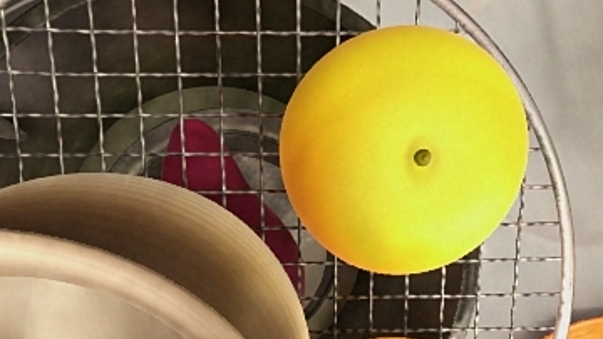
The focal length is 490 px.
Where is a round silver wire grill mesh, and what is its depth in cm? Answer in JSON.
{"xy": [563, 318], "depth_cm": 19.1}
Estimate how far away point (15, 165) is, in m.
0.224
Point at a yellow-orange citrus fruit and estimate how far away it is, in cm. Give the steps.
Position in the image: (364, 180)
Opposite edges: (403, 25), (403, 273)
Size in the image = 273 - 25 = 248 px
Real size ~ 6.8 cm
Depth = focal length * real size / size in the image = 490 * 6.8 / 248 = 13.4 cm
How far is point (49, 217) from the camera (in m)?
0.095
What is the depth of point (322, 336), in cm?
28.5
